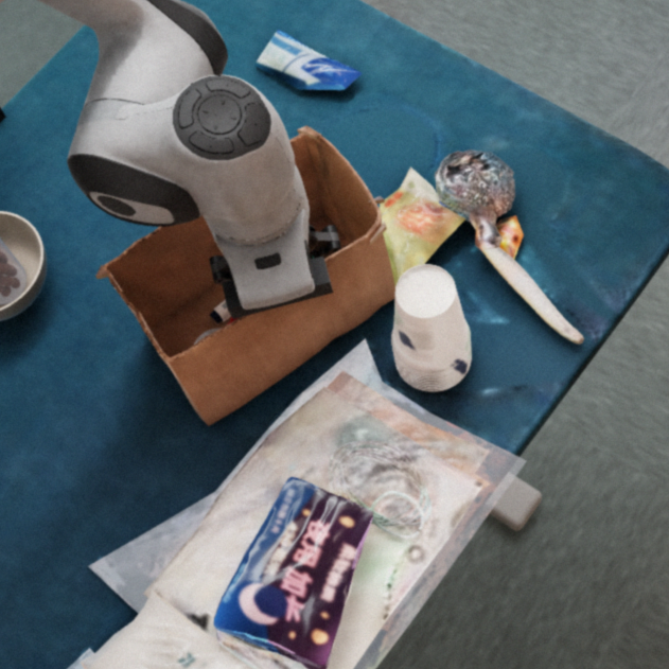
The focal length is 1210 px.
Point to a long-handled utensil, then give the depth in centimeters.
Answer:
[458,179], 120.1 centimeters

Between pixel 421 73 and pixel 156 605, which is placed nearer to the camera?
pixel 156 605

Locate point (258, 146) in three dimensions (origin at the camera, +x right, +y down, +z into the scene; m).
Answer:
(-0.056, -0.138, 0.885)

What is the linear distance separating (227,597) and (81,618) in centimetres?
15.6

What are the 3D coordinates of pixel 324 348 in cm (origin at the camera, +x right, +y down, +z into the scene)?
(-1.0, 1.4, 120.4)

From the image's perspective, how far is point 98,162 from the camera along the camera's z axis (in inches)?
36.37

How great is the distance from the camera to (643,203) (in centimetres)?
123.0

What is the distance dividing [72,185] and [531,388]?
0.549 metres

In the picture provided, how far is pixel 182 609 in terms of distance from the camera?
1.105m

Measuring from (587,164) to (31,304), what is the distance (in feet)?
1.970

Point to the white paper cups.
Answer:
(439, 328)

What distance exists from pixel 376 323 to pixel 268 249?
0.237 metres

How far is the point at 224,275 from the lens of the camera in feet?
3.692

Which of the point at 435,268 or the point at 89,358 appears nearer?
the point at 435,268

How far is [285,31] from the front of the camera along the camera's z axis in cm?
137.9

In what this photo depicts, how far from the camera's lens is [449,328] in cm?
107.2

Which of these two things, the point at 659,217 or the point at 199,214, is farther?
the point at 659,217

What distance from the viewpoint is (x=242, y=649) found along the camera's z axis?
1060mm

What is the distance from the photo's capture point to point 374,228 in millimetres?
1074
